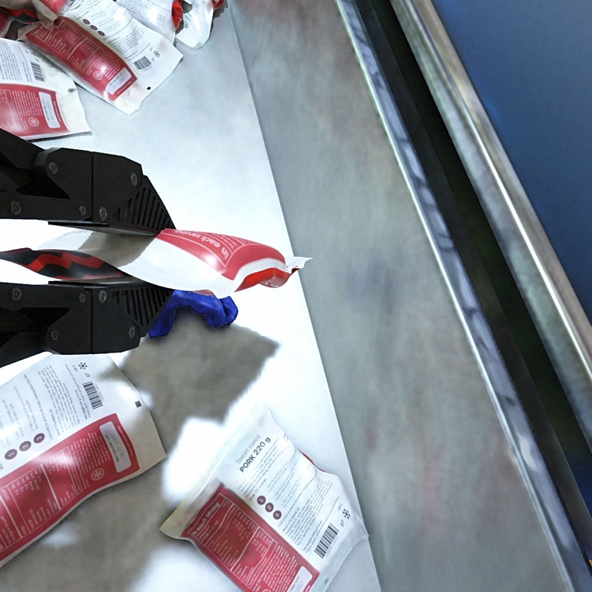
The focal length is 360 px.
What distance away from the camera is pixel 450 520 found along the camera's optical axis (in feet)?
0.934

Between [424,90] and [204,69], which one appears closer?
[424,90]

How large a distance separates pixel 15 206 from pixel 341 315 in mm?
332

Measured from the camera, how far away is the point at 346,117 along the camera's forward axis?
13.84 inches

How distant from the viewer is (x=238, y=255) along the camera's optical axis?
180mm

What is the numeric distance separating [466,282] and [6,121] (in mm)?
519

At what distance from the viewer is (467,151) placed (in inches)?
9.82

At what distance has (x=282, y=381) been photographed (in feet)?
1.426

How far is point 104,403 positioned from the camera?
351 millimetres

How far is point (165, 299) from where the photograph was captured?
18.9cm

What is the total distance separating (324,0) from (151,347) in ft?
1.321

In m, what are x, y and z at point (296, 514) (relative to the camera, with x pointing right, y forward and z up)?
(0.001, 0.360, -0.217)

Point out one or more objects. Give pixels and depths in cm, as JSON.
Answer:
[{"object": "packet", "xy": [107, 47], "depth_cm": 49.1}]

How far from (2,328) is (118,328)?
0.159 ft

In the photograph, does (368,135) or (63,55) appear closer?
(368,135)

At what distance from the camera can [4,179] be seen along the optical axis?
0.321 ft

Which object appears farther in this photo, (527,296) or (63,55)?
(63,55)

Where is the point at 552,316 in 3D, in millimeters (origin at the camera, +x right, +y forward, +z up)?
(148, 210, -12)
